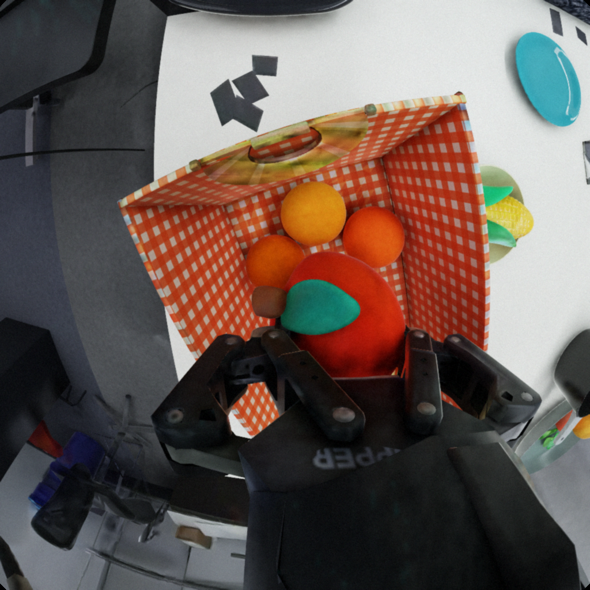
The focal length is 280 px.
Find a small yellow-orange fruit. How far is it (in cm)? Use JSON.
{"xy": [317, 215], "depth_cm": 17.4}
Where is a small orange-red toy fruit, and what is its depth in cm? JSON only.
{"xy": [374, 233], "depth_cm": 17.9}
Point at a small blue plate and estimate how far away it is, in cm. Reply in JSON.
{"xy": [558, 112], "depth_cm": 14.9}
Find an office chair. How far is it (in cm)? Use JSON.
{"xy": [71, 491], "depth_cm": 86.4}
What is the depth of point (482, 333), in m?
0.150
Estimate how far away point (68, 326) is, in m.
1.257
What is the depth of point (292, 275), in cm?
15.3
